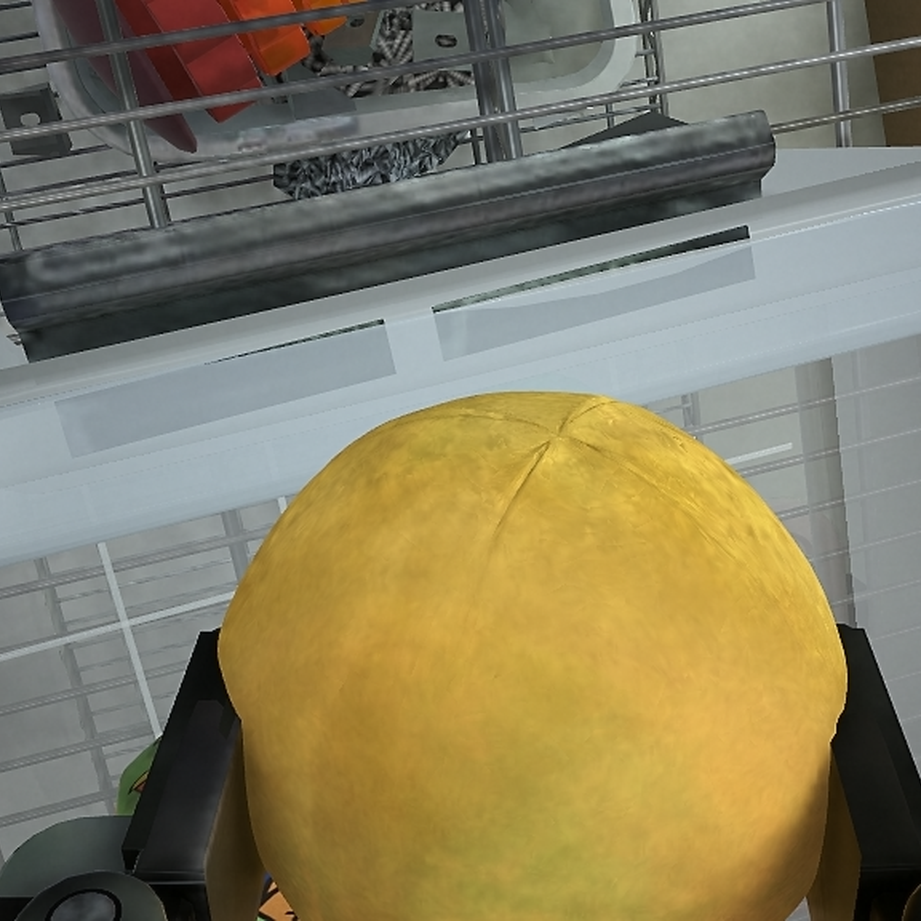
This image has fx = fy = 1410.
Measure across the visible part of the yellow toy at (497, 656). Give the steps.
Real size ~ 6.0 cm
Edge pixels: (217, 656), (843, 656)
Size in pixels = 843 - 217 = 626 px
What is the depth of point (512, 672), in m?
0.117
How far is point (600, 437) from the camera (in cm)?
13.3
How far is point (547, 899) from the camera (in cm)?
12.0
